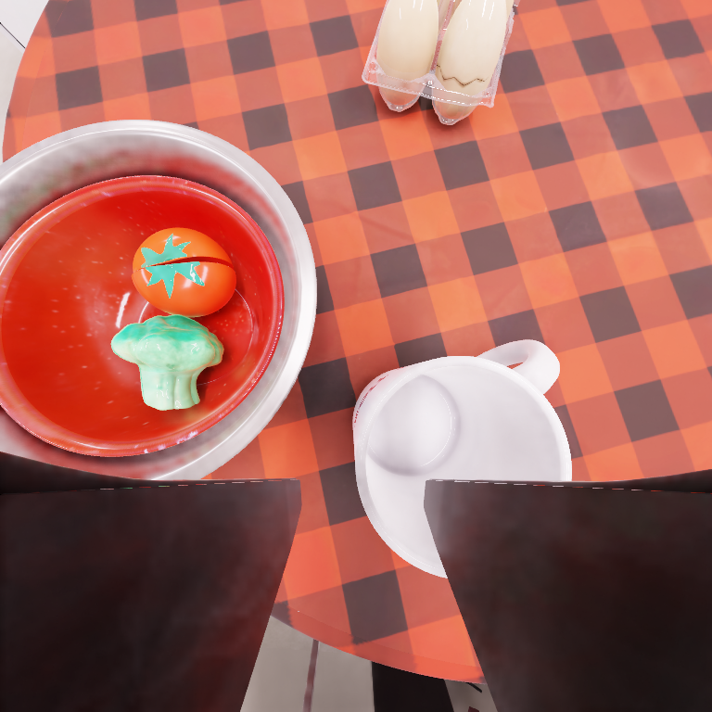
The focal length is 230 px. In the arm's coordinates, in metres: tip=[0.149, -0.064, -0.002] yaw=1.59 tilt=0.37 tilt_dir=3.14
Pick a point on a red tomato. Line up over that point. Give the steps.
Red tomato: pixel (185, 292)
Where the gripper would land: (362, 484)
Gap right in the image ≈ -0.109 m
Gap up in the image ≈ 0.095 m
Image right, in the arm's axes = (cos(yaw), sin(yaw)) = (cos(1.59), sin(1.59)) = (-0.019, 1.000)
Image up, in the arm's axes = (-sin(yaw), cos(yaw)) = (-1.000, -0.019)
Move = gap right × image right + gap up × image up = -0.109 × (-0.019, 1.000) + 0.095 × (-1.000, -0.019) = (-0.093, -0.111) m
Target = tip + move = (0.149, -0.064) + (-0.093, -0.111) = (0.056, -0.175) m
Distance to move = √((-0.093)² + (-0.111)²) = 0.145 m
Lined up before the move (within 0.02 m)? 0.145 ≥ 0.02, so no
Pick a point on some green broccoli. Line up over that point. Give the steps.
Green broccoli: pixel (162, 356)
Where the gripper would land: (362, 484)
Gap right in the image ≈ -0.111 m
Gap up in the image ≈ 0.053 m
Image right, in the arm's axes = (cos(yaw), sin(yaw)) = (cos(1.59), sin(1.59)) = (-0.019, 1.000)
Image up, in the arm's axes = (-sin(yaw), cos(yaw)) = (-1.000, -0.019)
Move = gap right × image right + gap up × image up = -0.111 × (-0.019, 1.000) + 0.053 × (-1.000, -0.019) = (-0.051, -0.112) m
Target = tip + move = (0.149, -0.064) + (-0.051, -0.112) = (0.098, -0.176) m
Distance to move = √((-0.051)² + (-0.112)²) = 0.123 m
Lined up before the move (within 0.02 m)? 0.123 ≥ 0.02, so no
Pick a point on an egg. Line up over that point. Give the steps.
Egg: pixel (476, 56)
Where the gripper would land: (362, 484)
Gap right in the image ≈ 0.084 m
Gap up in the image ≈ 0.262 m
Image right, in the arm's axes = (cos(yaw), sin(yaw)) = (cos(1.59), sin(1.59)) = (-0.019, 1.000)
Image up, in the arm's axes = (-sin(yaw), cos(yaw)) = (-1.000, -0.019)
Move = gap right × image right + gap up × image up = 0.084 × (-0.019, 1.000) + 0.262 × (-1.000, -0.019) = (-0.264, 0.079) m
Target = tip + move = (0.149, -0.064) + (-0.264, 0.079) = (-0.115, 0.015) m
Distance to move = √((-0.264)² + 0.079²) = 0.276 m
Lined up before the move (within 0.02 m)? 0.276 ≥ 0.02, so no
